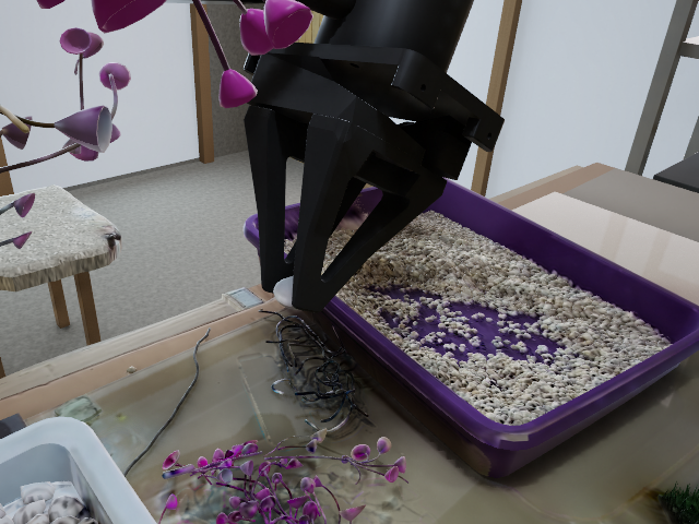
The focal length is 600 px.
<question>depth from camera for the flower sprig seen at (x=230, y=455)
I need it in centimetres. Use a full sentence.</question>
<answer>Relative to the camera, the flower sprig seen at (x=230, y=455) sits at a depth of 32.0 cm.</answer>
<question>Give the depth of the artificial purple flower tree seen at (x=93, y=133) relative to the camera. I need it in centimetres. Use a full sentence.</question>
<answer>The estimated depth of the artificial purple flower tree seen at (x=93, y=133) from the camera is 12.9 cm.</answer>
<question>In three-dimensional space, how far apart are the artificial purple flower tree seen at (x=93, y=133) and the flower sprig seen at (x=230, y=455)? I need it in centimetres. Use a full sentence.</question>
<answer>The artificial purple flower tree seen at (x=93, y=133) and the flower sprig seen at (x=230, y=455) sit about 23.2 cm from each other.</answer>
